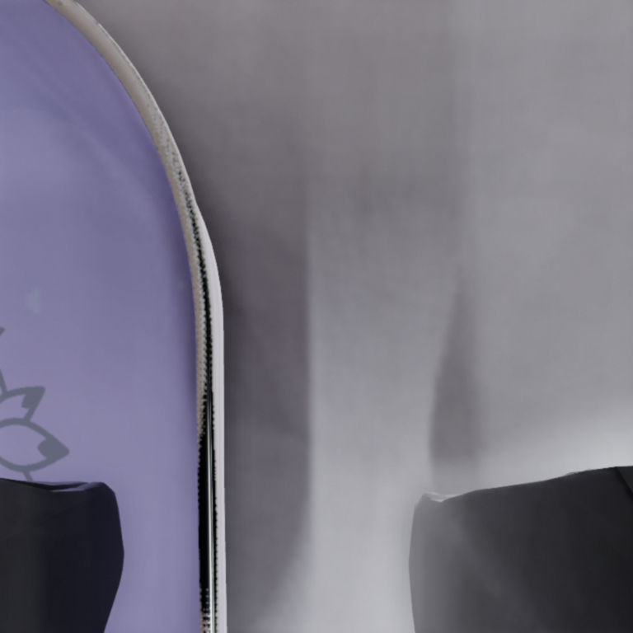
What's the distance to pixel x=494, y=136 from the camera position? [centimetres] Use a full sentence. From the viewpoint of this photo, pixel x=494, y=136 is 10.2 cm away.
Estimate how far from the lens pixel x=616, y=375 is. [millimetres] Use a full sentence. From the viewpoint of this photo, pixel x=616, y=375 is 98 mm away.
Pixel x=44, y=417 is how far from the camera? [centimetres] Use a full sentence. The distance between the lens and pixel x=44, y=417 is 13.1 cm.
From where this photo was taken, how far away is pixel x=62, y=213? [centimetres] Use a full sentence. From where the picture was taken, pixel x=62, y=213 is about 12.7 cm away.
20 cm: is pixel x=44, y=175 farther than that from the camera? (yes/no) no
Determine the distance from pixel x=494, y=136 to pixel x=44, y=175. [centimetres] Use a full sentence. distance from pixel x=494, y=136 to pixel x=44, y=175 is roughly 7.5 cm
